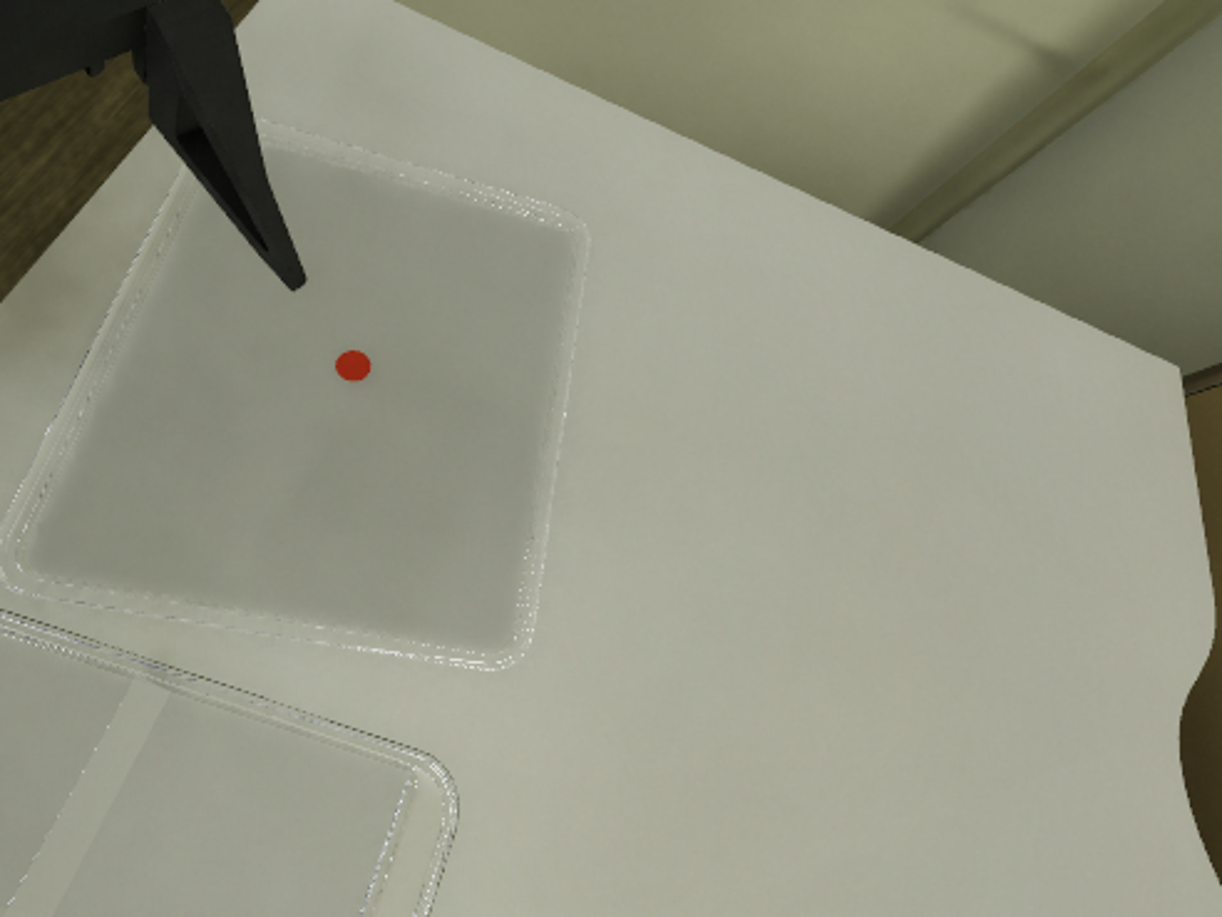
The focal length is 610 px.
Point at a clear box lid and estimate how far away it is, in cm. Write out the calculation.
Location: (440, 421)
Edge pixels: (90, 348), (563, 427)
Apparent size = √((563 − 90)² + (427 − 348)²) = 480 px
True size ≈ 25.4 cm
Distance from the camera = focal length × true size / apparent size = 610 × 25.4 / 480 = 32.3 cm
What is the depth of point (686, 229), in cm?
45.4
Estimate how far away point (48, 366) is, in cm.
31.5
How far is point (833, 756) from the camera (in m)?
0.341
